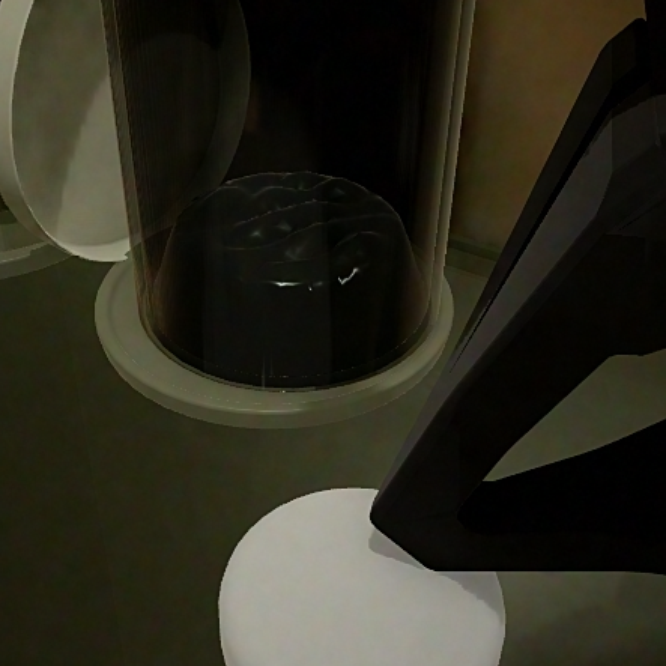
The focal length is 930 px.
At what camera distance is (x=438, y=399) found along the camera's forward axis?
12.5cm

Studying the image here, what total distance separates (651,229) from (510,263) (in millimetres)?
34

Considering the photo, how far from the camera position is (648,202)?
8.1cm

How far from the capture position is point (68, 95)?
0.209 metres

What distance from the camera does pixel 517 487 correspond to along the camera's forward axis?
138 mm

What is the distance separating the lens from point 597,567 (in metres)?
0.130

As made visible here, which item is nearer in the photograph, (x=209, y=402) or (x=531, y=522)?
(x=531, y=522)

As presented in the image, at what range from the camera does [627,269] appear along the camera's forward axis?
0.085 meters

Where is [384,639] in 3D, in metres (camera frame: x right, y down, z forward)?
(0.007, 0.044, 0.136)

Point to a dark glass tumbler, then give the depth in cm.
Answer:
(337, 20), 14.6 cm

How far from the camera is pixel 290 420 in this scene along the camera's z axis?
0.187 metres

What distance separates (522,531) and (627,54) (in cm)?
6.5

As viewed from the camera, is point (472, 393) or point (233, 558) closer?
point (472, 393)

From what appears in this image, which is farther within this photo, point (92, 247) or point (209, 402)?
point (92, 247)

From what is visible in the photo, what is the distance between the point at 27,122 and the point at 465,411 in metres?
0.132

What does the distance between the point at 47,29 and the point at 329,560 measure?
0.130m

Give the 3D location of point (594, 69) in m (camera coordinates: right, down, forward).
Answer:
(0.032, -0.032, 0.113)

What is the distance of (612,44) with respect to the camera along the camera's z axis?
0.358 ft

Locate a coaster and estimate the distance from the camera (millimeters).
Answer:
(136, 351), 202 millimeters
